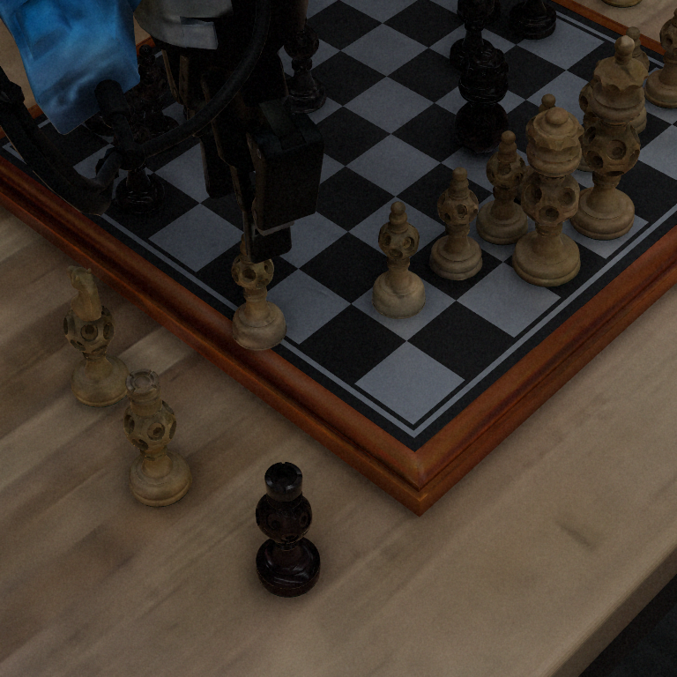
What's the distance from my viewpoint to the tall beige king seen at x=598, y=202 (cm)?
81.2 cm
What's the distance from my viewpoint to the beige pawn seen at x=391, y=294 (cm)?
77.4 cm
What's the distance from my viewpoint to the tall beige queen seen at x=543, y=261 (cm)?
79.0 cm
